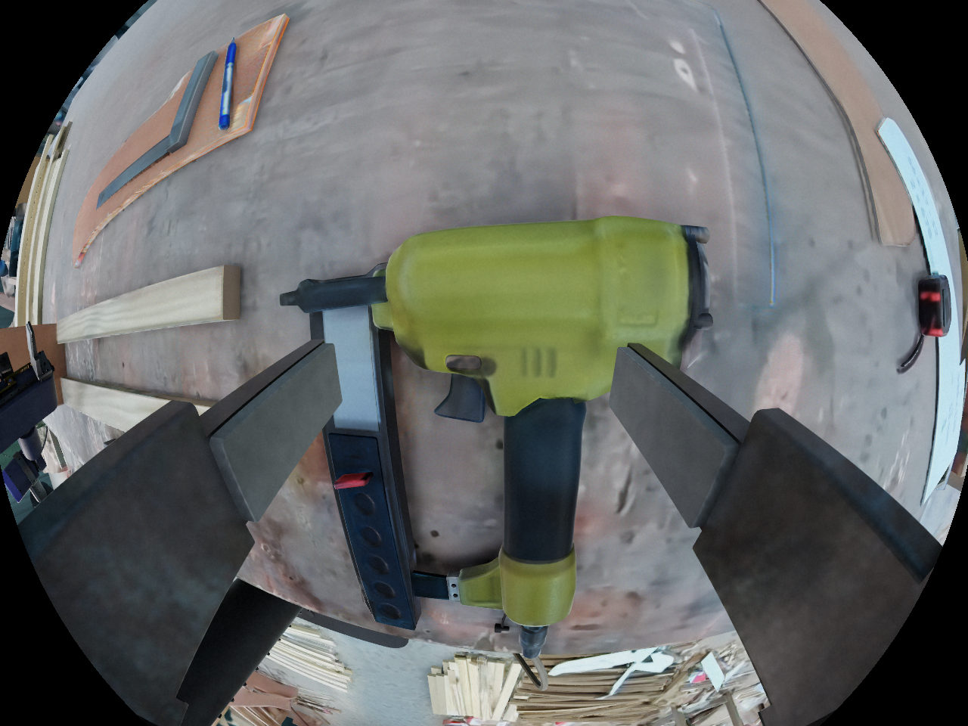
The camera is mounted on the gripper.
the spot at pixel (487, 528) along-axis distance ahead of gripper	9.0cm
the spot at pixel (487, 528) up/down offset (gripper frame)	down 16.0cm
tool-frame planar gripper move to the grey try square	left 31.7cm, up 18.1cm
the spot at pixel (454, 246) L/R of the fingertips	left
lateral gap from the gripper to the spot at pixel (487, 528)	right 0.6cm
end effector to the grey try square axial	18.8cm
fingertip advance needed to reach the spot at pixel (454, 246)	7.9cm
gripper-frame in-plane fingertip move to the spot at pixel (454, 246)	left 1.0cm, up 3.1cm
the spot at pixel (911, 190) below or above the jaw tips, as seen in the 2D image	above
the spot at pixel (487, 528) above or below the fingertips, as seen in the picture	below
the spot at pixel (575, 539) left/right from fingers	right 7.1cm
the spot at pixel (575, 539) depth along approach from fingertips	8.0cm
